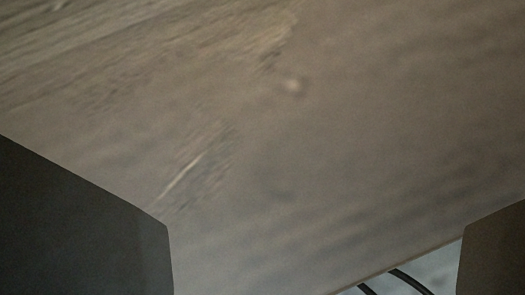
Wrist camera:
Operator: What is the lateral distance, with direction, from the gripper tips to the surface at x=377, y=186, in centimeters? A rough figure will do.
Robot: I need to move sideways to line up with the surface at x=377, y=186, and the move is 2cm to the right.
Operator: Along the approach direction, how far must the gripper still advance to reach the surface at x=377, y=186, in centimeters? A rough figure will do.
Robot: Looking down the gripper's axis, the fingertips are behind the surface at x=377, y=186 by 11cm.
